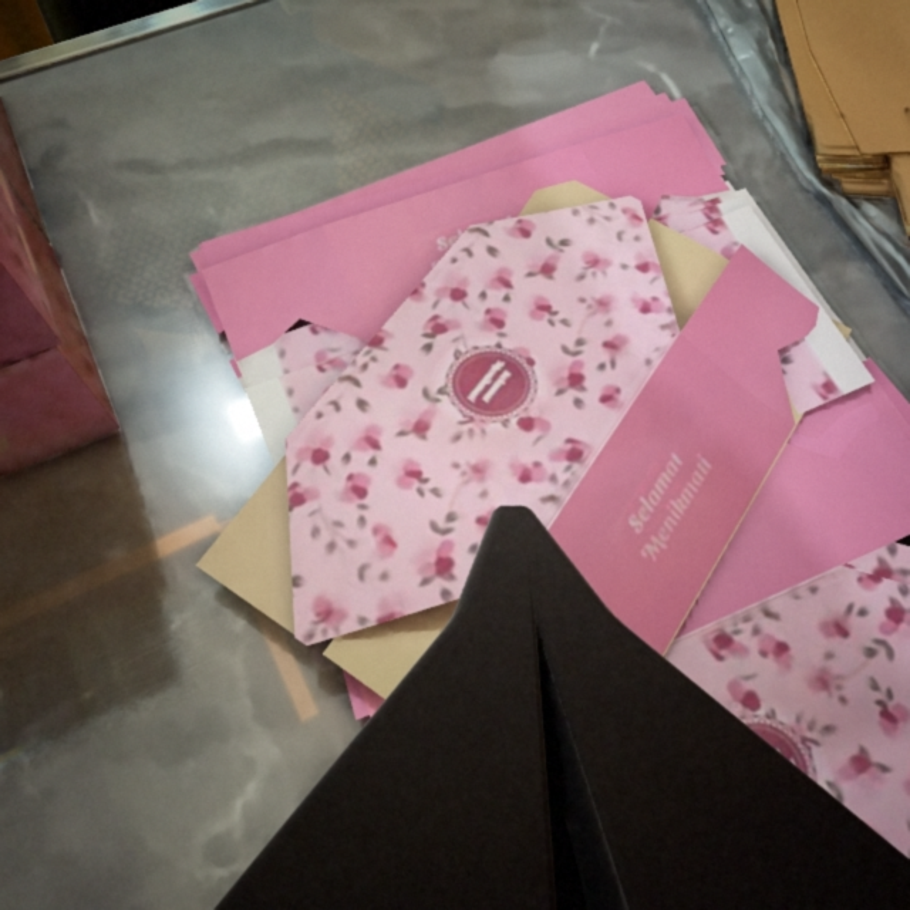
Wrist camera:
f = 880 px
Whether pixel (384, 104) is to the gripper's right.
no
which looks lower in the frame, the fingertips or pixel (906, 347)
The fingertips are lower in the frame.
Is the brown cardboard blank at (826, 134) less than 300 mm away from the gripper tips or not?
no
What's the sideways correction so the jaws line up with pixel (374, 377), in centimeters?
Roughly 4.3 cm left for pixel (374, 377).
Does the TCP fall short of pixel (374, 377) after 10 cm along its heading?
yes
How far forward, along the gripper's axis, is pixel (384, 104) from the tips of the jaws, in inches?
17.1 in.
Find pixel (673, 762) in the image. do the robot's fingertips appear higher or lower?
The robot's fingertips are higher in the image.
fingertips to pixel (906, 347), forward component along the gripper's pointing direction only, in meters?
About 0.296 m, forward only.
